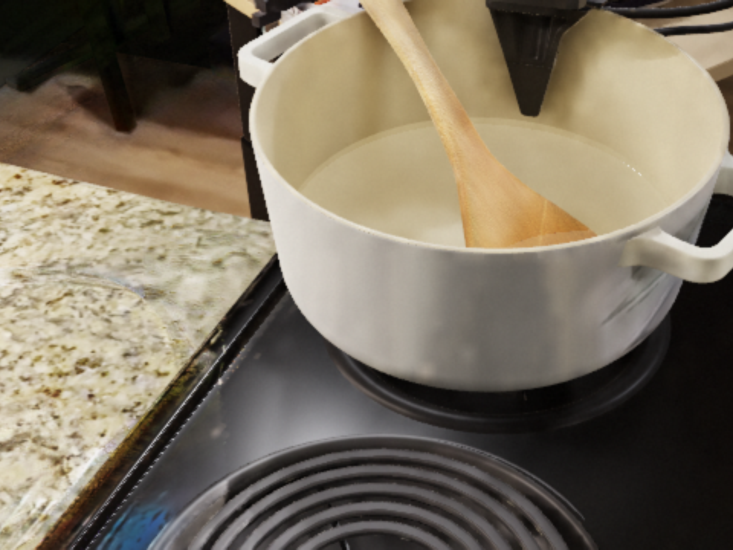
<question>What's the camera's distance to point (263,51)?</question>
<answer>664 millimetres</answer>
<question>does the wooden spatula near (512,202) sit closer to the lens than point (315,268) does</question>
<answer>no</answer>
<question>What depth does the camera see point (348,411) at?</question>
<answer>615 millimetres</answer>
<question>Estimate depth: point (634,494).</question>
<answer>562 millimetres</answer>
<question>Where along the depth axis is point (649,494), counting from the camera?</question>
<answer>561 millimetres</answer>
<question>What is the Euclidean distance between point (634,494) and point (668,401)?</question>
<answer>71 millimetres</answer>
